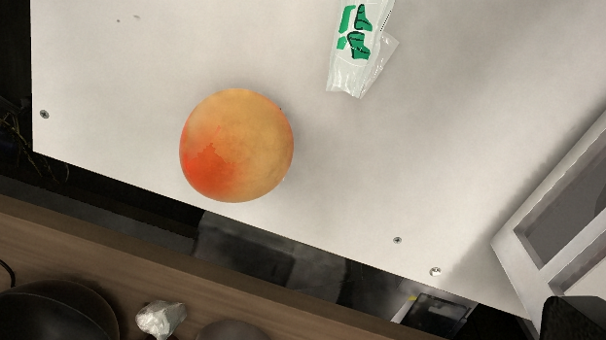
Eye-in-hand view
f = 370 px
| the clear plastic bag seen at [358, 40] z-depth | 8.4 inches |
| the crumpled wrapper seen at [167, 314] depth | 18.7 inches |
| the peach seen at [217, 154] depth estimate | 7.9 inches |
| sensor-to-pixel [334, 138] distance | 10.7 inches |
| camera-to-pixel [359, 200] distance | 11.7 inches |
